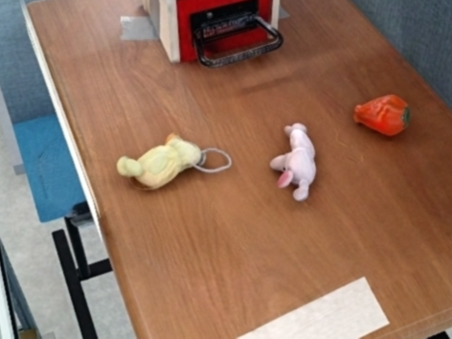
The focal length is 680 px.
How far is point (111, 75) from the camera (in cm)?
77.9
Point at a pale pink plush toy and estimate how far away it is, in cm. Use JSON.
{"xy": [303, 175], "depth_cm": 65.7}
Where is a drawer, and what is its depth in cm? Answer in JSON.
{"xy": [195, 12], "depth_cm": 75.1}
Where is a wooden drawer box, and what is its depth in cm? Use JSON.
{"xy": [162, 27], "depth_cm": 79.3}
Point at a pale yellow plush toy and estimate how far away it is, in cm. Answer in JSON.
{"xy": [157, 164], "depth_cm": 65.3}
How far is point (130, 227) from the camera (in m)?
0.636
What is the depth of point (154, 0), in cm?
79.4
